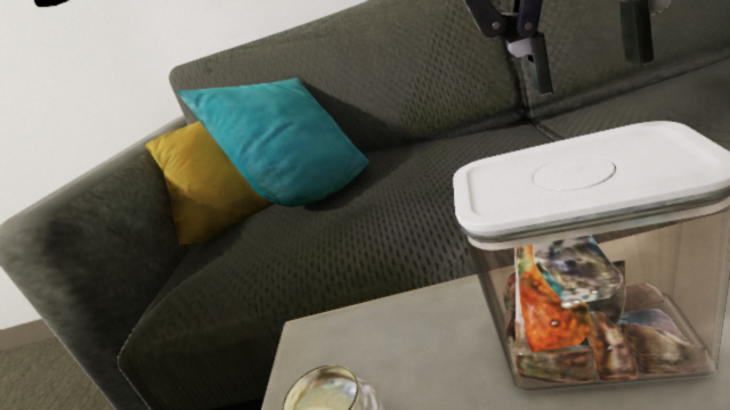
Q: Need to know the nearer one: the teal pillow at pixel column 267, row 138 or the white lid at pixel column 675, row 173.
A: the white lid
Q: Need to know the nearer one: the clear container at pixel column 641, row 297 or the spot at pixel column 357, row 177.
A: the clear container at pixel column 641, row 297
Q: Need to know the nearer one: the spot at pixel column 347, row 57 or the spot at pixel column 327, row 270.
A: the spot at pixel column 327, row 270
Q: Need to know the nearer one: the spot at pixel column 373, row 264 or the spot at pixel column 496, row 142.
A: the spot at pixel column 373, row 264
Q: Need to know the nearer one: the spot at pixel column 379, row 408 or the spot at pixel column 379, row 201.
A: the spot at pixel column 379, row 408
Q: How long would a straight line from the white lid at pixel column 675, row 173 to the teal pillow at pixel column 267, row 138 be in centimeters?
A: 63.3 centimetres
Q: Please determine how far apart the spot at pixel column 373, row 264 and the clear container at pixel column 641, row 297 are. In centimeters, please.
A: 38.7 centimetres
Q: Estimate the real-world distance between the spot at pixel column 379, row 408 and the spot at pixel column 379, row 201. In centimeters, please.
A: 47.9 centimetres
